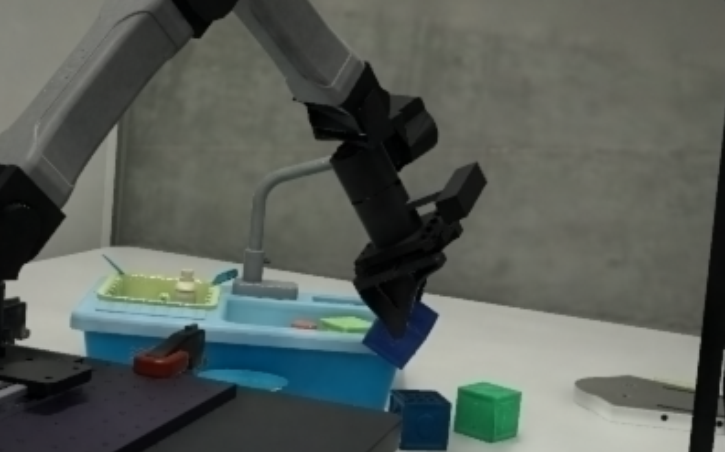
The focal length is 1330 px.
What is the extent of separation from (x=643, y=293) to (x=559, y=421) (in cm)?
76.0

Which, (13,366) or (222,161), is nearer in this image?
(13,366)

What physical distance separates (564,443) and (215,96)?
48.90 inches

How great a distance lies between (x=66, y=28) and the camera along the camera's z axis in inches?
91.46

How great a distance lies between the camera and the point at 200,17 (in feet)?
3.649

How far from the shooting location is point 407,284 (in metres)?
1.373

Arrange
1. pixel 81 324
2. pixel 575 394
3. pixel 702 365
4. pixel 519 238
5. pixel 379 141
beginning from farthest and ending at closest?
pixel 519 238
pixel 575 394
pixel 81 324
pixel 379 141
pixel 702 365

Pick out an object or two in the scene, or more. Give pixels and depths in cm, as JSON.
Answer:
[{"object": "yellow plate rack", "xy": [132, 291], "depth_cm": 169.9}, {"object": "grey mounting plate", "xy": [647, 398], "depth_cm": 169.3}, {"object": "grey toy faucet", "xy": [246, 288], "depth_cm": 168.1}, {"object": "dark blue block", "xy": [427, 418], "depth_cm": 142.2}, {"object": "green block", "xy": [478, 405], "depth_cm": 149.2}]

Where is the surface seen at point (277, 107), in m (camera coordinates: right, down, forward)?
(-0.159, -0.222, 2.495)

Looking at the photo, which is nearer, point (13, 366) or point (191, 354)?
point (13, 366)

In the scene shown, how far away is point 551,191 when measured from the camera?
92.53 inches

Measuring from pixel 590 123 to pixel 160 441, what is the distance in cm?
148.2

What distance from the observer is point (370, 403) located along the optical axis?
1.530 m

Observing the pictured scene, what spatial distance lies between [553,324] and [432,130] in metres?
0.933

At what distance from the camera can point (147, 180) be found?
2.589 meters

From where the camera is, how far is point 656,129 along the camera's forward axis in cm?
228.6

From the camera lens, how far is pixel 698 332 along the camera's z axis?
90.24 inches

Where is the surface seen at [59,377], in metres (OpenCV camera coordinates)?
(-0.225, 0.113, 0.997)
